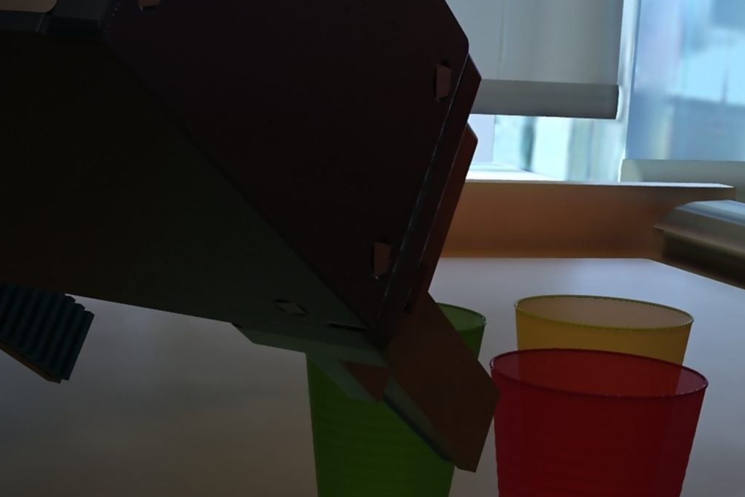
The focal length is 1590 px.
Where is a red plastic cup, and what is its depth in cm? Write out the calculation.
Position in the image: (603, 415)
Endpoints: (497, 476), (680, 494)
Size in pixels = √((680 - 497)² + (494 - 476)²) = 184 px
Real size ≈ 6.2 cm
Depth = focal length × real size / size in pixels = 1590 × 6.2 / 184 = 53.6 cm
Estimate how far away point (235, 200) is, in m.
0.171
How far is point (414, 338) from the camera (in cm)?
26.5
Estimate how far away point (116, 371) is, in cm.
88.3
